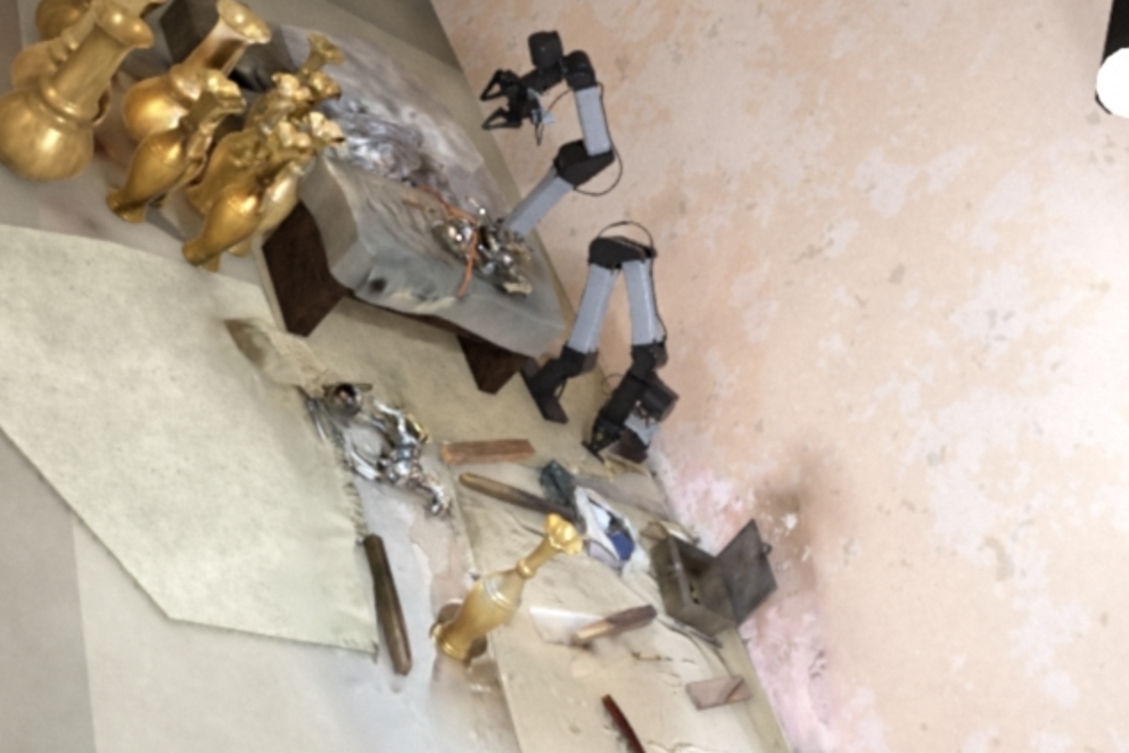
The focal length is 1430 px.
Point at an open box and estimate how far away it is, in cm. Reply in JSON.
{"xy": [719, 584], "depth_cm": 304.3}
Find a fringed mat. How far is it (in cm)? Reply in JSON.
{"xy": [247, 491], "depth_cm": 229.9}
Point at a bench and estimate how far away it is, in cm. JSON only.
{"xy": [311, 286], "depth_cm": 270.1}
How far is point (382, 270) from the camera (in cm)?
267.7
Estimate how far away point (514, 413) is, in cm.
308.9
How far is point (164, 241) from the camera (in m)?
2.663
